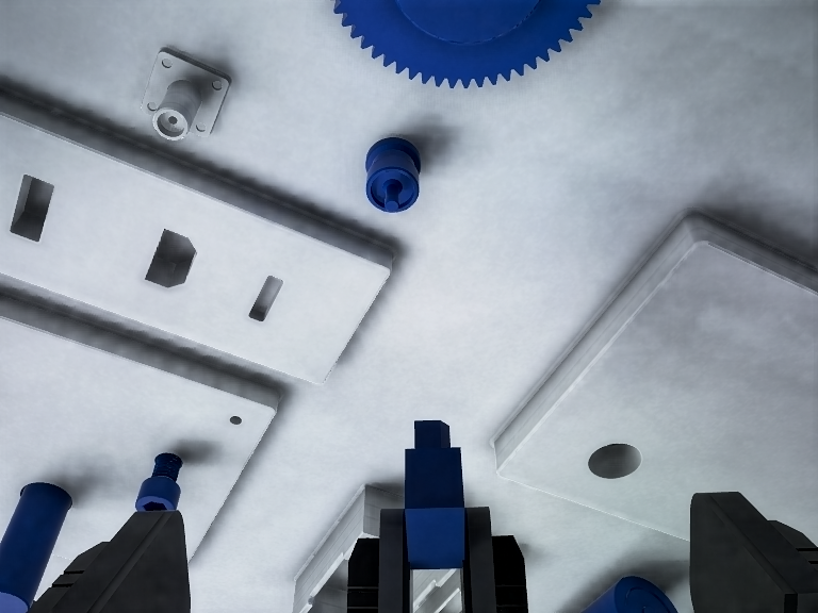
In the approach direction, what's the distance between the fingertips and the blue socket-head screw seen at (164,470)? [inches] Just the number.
4.7
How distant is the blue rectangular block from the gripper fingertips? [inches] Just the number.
1.1
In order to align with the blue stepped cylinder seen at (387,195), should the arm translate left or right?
left
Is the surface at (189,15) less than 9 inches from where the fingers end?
yes
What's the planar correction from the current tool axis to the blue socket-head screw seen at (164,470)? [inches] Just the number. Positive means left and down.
[+3.4, +1.2]
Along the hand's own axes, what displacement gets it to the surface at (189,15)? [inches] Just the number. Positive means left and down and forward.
[+2.2, -3.9, +2.4]
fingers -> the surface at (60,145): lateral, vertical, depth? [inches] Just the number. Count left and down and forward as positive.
[+3.6, -2.8, +2.7]
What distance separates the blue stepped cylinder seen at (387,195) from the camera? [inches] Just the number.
8.0
